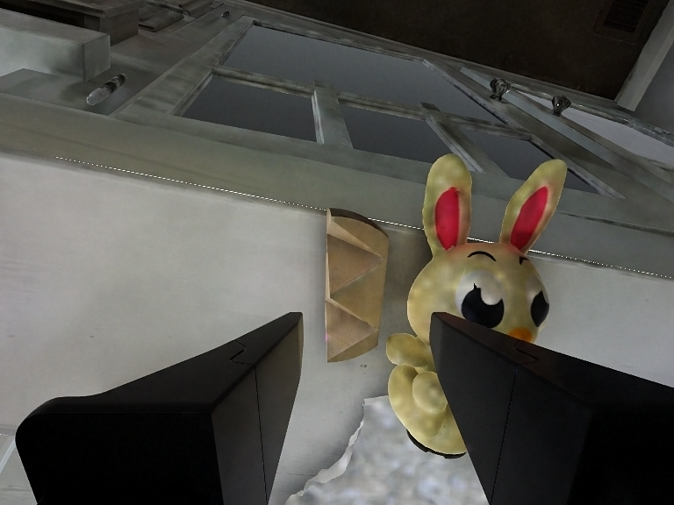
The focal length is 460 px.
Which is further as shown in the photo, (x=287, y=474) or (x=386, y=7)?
(x=386, y=7)

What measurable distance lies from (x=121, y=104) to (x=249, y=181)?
19.7 cm

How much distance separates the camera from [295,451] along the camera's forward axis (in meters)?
0.277

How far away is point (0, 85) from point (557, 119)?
27.26 inches

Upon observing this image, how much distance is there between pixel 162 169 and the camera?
0.189 m

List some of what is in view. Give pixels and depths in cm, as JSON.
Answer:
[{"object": "light brown angular block", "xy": [361, 298], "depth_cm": 18.9}]

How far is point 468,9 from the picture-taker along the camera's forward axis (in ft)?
3.709

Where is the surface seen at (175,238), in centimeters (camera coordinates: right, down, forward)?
(-6.9, -0.6, 19.6)

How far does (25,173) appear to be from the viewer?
176 mm

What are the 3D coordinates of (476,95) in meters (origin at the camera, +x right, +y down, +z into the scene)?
(0.221, -0.250, 0.726)

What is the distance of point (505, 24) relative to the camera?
115.5 cm

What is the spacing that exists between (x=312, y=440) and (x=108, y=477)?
0.219 meters

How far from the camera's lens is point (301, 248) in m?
0.203

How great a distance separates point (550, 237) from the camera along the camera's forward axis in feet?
0.773

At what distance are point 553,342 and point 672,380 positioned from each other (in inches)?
3.49

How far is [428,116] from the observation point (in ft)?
1.740

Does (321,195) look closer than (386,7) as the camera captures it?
Yes

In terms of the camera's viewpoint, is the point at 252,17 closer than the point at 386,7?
Yes
